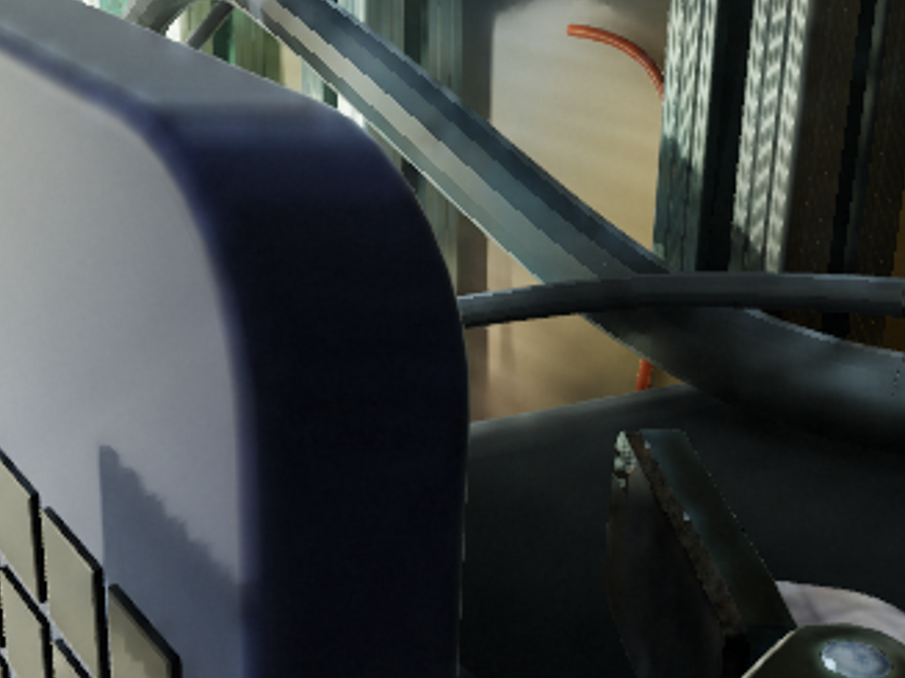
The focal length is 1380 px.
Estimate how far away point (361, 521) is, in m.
0.124
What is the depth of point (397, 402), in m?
0.122
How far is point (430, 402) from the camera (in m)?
0.124
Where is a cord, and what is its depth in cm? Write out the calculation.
Location: (828, 369)
Endpoints: (868, 447), (885, 348)
Size in pixels = sqrt((885 - 868)^2 + (447 - 348)^2) = 100 px
Real size ≈ 2.0 cm
Distance from the camera = focal length * real size / size in pixels = 1380 * 2.0 / 100 = 27.6 cm
